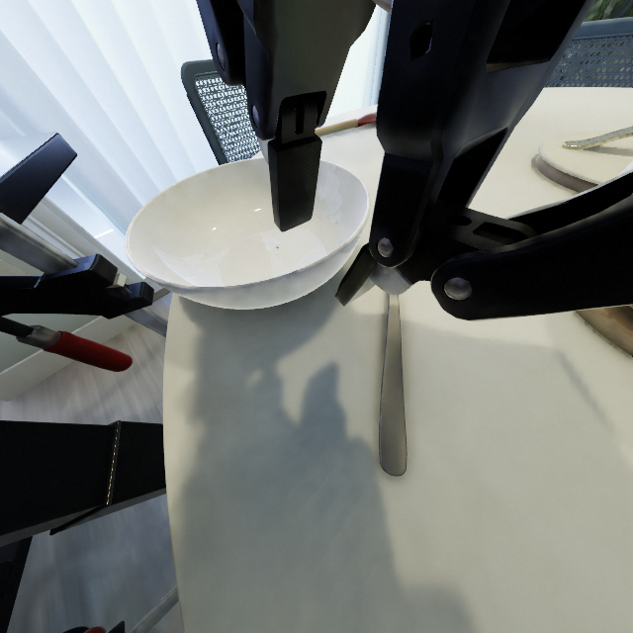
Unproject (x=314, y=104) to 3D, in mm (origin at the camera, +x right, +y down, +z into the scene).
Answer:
(-1, -72, 63)

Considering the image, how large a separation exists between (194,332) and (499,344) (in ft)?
0.731

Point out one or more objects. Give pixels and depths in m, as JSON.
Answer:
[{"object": "chair", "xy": [587, 31], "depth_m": 0.544}, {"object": "white bowl", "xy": [236, 246], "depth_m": 0.189}, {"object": "red spatula", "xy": [350, 125], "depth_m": 0.392}]

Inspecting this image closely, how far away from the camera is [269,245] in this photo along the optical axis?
18.8 cm

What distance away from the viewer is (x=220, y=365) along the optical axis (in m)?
0.130

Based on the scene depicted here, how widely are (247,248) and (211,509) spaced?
0.191 meters

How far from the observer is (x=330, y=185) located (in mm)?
181

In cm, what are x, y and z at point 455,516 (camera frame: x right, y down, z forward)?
(6.3, 9.1, 8.4)

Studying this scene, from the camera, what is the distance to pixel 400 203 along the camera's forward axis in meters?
0.038

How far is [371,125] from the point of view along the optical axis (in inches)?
16.24

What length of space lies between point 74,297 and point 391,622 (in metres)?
0.259

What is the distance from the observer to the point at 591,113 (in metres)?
0.367

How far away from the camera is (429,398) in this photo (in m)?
0.111

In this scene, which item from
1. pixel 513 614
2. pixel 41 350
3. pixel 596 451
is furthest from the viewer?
pixel 41 350

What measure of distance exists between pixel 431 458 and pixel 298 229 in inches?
8.26

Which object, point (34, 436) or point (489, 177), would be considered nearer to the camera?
point (34, 436)

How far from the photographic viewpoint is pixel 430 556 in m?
0.079

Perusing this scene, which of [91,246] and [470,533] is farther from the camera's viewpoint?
[91,246]
